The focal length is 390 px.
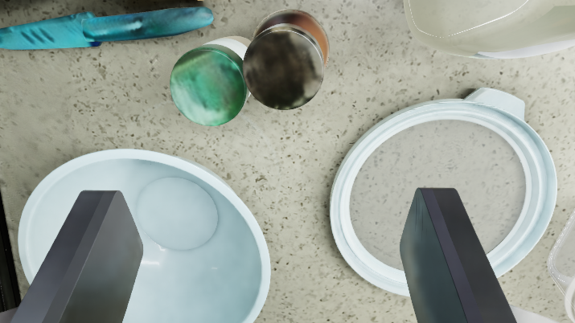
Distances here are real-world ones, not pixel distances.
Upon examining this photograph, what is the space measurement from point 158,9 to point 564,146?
1.136 ft

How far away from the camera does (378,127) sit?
30.7cm

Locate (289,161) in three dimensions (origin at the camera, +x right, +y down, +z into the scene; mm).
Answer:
(1, 0, 338)

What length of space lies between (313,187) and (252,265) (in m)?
0.085

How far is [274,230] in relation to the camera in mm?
363

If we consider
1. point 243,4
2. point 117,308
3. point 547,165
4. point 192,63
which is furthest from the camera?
point 547,165

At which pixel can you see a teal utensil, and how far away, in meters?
(122, 24), 0.289 meters

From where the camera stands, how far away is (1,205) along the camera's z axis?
0.363 m

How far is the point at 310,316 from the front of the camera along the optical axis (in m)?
0.399

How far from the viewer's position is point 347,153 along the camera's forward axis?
1.094 feet

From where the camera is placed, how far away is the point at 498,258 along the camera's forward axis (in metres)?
0.357

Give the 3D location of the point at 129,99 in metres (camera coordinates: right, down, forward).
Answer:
(-0.131, -0.052, 0.322)

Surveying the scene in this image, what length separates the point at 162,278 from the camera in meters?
0.364

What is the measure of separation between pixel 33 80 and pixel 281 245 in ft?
0.839

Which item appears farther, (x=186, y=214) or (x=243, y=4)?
(x=186, y=214)

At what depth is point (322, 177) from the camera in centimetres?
34.2

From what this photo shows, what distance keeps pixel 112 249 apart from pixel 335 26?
26.3cm

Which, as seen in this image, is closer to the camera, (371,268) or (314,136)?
(314,136)
